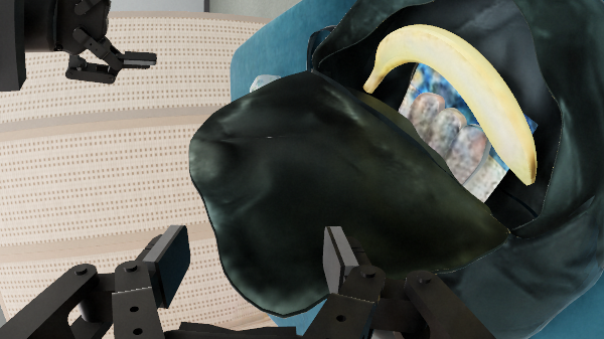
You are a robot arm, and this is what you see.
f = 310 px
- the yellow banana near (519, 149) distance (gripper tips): 18cm
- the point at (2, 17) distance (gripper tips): 26cm
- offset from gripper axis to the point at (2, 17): left: 21cm / up: 15cm
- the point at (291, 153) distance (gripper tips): 10cm
